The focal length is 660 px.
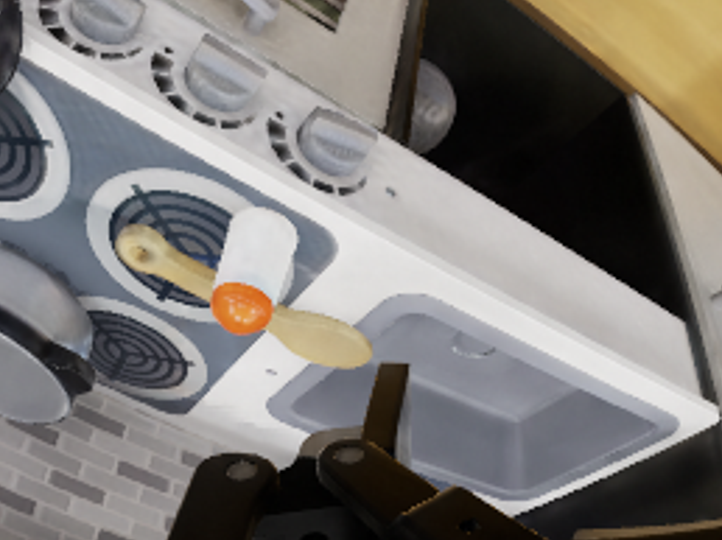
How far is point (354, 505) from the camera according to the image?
98 millimetres

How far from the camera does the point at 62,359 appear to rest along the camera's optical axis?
35.1cm

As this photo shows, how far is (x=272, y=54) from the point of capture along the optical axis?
38.5 cm

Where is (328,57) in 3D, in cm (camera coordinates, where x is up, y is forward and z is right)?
(13.8, 41.8, -2.3)

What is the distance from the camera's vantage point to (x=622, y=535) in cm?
8.7

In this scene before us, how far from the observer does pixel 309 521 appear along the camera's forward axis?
105mm

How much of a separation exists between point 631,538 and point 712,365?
1.478ft

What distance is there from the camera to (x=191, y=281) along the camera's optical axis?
34.8cm

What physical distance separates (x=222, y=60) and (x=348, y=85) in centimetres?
11.5

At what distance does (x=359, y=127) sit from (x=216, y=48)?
3.41 inches

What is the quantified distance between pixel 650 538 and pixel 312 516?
53 millimetres

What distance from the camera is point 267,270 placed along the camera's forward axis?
0.295 m

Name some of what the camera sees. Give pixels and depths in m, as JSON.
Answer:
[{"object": "wooden spoon", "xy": [337, 345], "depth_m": 0.377}, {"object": "hob knob", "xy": [326, 149], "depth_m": 0.338}, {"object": "white bottle", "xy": [264, 275], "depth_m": 0.293}, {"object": "grey cooking pot", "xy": [6, 362], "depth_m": 0.435}]

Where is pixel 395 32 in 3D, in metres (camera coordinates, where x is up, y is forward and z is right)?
(0.184, 0.491, 0.025)

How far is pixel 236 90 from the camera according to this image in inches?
12.70
